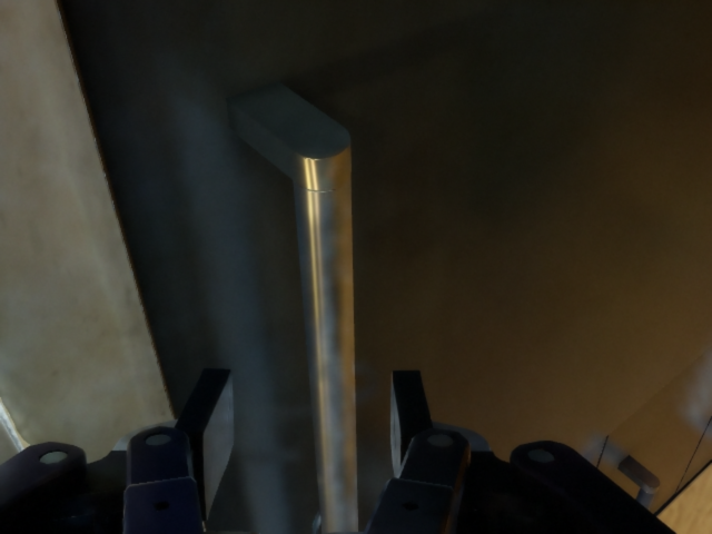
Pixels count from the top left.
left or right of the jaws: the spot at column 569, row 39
right
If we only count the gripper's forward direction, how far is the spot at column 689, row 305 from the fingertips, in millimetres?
307
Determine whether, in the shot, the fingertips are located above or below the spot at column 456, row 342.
below
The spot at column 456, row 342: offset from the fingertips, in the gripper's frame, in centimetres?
5.3 right / 2.8 down / 11.7 forward
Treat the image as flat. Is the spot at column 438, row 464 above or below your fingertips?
below
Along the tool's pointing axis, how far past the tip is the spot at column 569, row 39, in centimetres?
8.5
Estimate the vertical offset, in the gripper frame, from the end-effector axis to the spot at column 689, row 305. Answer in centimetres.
7.4 down
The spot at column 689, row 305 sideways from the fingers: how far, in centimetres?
23.5 right
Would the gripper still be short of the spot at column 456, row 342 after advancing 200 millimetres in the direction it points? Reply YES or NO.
NO
